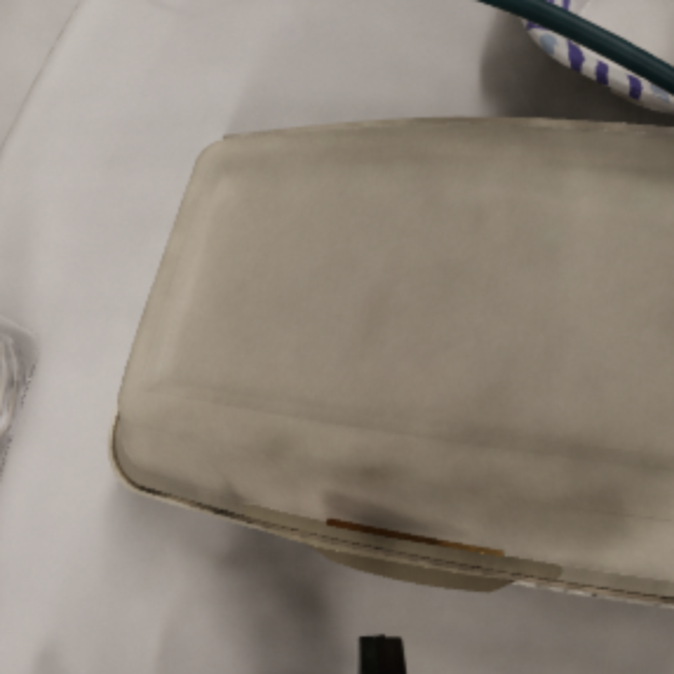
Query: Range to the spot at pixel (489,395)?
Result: 0.154 m
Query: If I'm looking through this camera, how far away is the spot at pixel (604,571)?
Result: 0.150 m
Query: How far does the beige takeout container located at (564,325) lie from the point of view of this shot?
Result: 0.153 m
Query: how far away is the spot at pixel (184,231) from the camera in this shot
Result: 0.205 m
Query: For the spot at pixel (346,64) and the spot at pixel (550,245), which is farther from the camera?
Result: the spot at pixel (346,64)
